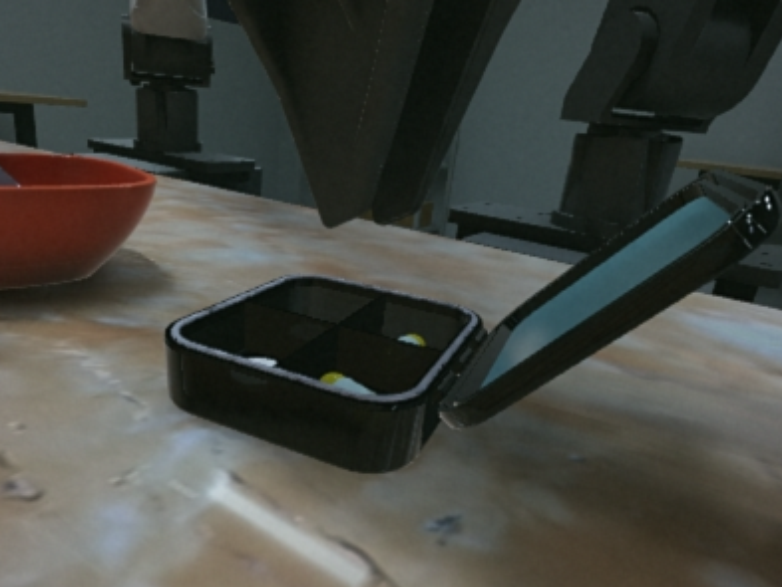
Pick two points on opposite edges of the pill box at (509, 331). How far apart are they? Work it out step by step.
True size ~ 10.2 cm
Endpoints: (185, 411), (710, 282)
Size in the image = sqrt((710 - 185)**2 + (411 - 282)**2) = 541 px
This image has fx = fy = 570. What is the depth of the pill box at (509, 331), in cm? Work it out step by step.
Depth = focal length * true size / size in the image = 570 * 10.2 / 541 = 10.7 cm
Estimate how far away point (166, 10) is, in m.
0.48
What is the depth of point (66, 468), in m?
0.11
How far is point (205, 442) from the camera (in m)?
0.12
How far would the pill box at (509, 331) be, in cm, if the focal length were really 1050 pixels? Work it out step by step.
Depth = focal length * true size / size in the image = 1050 * 10.2 / 541 = 19.8 cm
